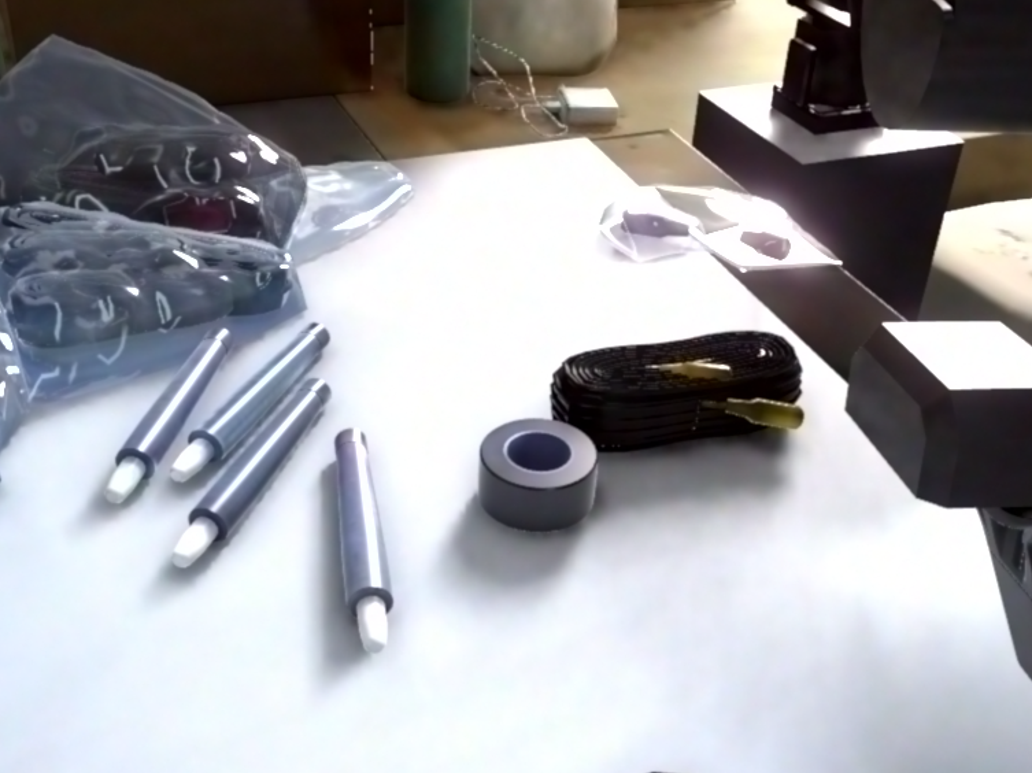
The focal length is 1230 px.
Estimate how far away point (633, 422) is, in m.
0.53
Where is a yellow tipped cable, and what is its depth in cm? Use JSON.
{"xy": [735, 362], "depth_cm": 55.0}
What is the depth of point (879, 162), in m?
0.86
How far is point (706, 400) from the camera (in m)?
0.54
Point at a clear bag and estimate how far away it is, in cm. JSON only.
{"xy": [725, 218], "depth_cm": 74.6}
